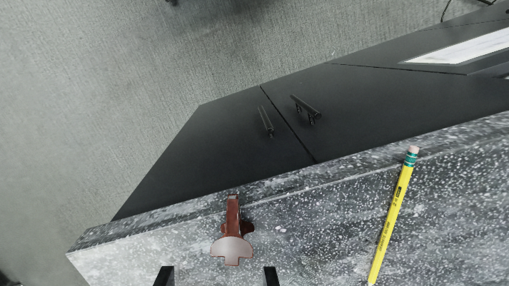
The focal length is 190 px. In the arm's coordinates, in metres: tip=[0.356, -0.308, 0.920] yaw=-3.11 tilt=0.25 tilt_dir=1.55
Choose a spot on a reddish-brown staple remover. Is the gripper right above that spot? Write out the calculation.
Reddish-brown staple remover: at (243, 248)
Where the gripper would land: (235, 81)
Error right in the image ≈ 0.017 m
Error up in the image ≈ -0.032 m
Image right, in the arm's axes = (cos(yaw), sin(yaw)) = (cos(-3.11), sin(-3.11)) = (-1.000, -0.032)
Image up, in the arm's axes = (-sin(yaw), cos(yaw)) = (0.032, -1.000)
Move = error right × image right + error up × image up = 0.017 × (-1.000, -0.032) + (-0.032) × (0.032, -1.000) = (-0.018, 0.031) m
Goal = tip + move = (0.356, -0.308) + (-0.018, 0.031) = (0.338, -0.277) m
Length of the move = √((-0.018)² + 0.031²) = 0.036 m
Lined up (within 0.02 m)? 0.036 ≥ 0.02, so no
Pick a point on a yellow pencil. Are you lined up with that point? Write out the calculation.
Yellow pencil: at (380, 257)
Where the gripper would land: (235, 81)
Error right in the image ≈ 0.169 m
Error up in the image ≈ -0.085 m
Image right, in the arm's axes = (cos(yaw), sin(yaw)) = (cos(-3.11), sin(-3.11)) = (-1.000, -0.032)
Image up, in the arm's axes = (-sin(yaw), cos(yaw)) = (0.032, -1.000)
Move = error right × image right + error up × image up = 0.169 × (-1.000, -0.032) + (-0.085) × (0.032, -1.000) = (-0.172, 0.080) m
Goal = tip + move = (0.356, -0.308) + (-0.172, 0.080) = (0.184, -0.228) m
Length of the move = √((-0.172)² + 0.080²) = 0.190 m
Lined up (within 0.02 m)? 0.190 ≥ 0.02, so no
